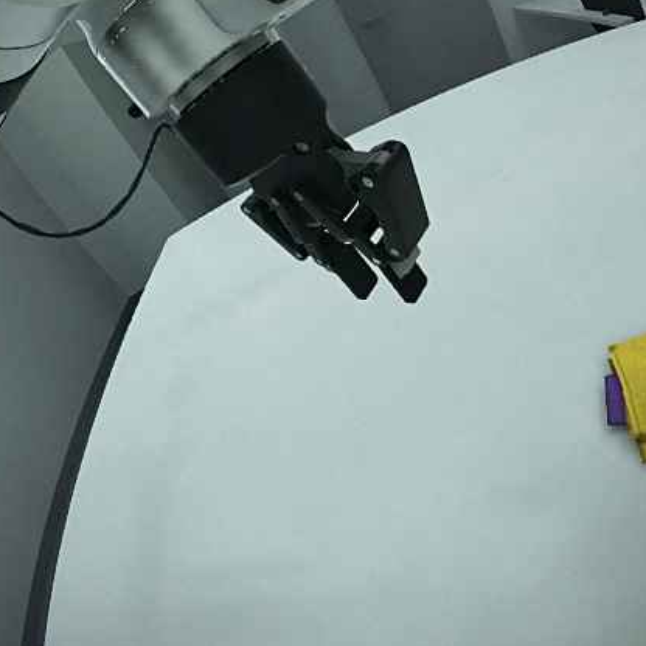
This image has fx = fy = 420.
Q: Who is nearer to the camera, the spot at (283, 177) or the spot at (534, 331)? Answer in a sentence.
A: The nearer one is the spot at (283, 177).
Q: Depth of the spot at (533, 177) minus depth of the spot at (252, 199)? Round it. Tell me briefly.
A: About 0.46 m.
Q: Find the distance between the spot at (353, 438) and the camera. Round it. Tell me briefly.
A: Somewhere near 0.56 m.
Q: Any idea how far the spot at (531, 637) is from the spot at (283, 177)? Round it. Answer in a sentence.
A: It comes to 0.45 m.
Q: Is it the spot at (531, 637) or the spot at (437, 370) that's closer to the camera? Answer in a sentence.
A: The closer one is the spot at (531, 637).
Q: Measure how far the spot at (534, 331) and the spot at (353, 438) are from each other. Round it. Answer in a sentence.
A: I'd say 0.29 m.
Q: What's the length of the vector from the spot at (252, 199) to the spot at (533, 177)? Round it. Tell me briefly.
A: Close to 0.68 m.
